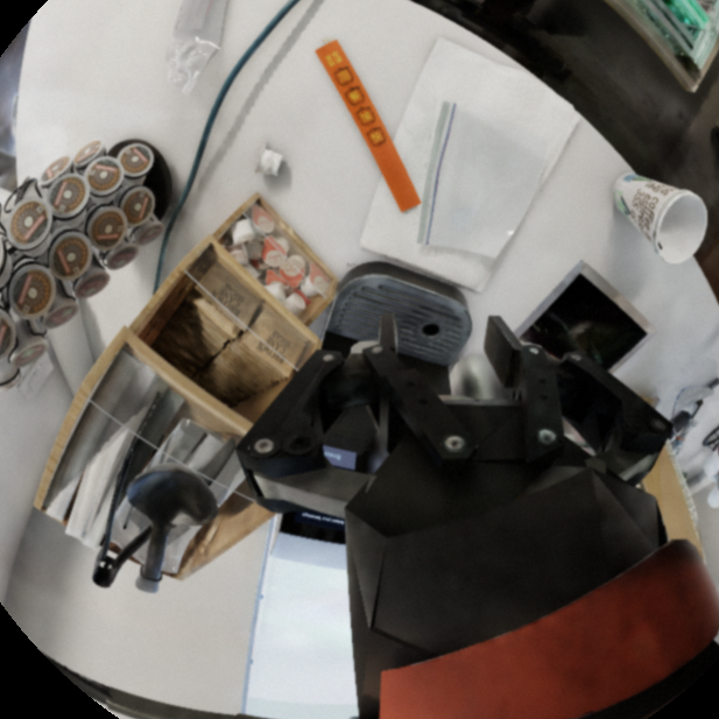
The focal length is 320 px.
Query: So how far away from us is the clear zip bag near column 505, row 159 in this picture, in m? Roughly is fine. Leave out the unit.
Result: 0.29
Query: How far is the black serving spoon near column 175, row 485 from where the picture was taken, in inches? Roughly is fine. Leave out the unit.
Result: 8
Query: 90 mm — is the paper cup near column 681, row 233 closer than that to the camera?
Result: No.
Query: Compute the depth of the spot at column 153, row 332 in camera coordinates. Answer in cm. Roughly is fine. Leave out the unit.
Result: 36
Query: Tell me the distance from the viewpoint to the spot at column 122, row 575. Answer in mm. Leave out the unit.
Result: 528
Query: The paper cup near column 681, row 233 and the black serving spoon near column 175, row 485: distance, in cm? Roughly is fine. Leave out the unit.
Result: 58
